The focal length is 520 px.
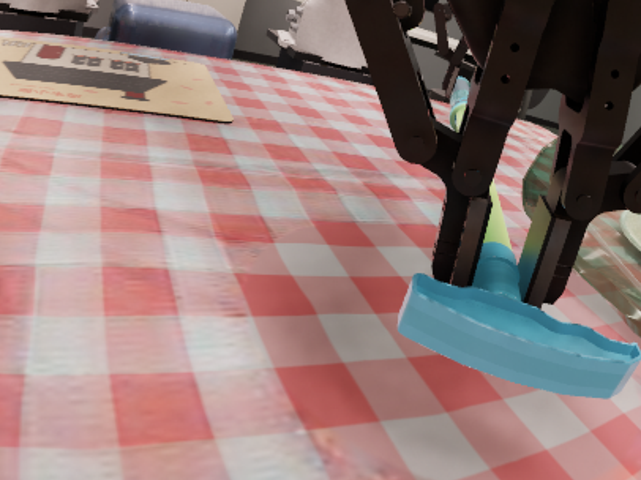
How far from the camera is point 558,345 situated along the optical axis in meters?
0.14

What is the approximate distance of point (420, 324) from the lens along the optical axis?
14.0cm

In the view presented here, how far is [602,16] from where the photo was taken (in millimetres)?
115

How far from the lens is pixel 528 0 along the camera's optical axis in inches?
4.57

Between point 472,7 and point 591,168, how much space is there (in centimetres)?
5.7

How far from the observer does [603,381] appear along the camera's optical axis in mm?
130

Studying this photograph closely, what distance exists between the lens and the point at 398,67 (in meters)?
0.14

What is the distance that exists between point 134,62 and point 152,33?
262mm

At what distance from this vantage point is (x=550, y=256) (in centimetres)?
15.0

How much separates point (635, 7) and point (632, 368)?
0.10 meters

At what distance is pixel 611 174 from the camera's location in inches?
5.50

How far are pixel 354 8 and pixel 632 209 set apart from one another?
101mm

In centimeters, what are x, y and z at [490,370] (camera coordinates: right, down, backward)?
(4.6, 3.6, -13.5)

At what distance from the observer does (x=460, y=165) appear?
5.70 inches

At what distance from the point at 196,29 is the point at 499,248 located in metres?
0.72

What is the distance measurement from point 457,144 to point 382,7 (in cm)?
4.5

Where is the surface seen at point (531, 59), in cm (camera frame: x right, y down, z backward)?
(5.5, -4.8, -12.4)

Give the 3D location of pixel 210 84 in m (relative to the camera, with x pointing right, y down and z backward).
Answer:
(-0.114, -0.156, -0.510)
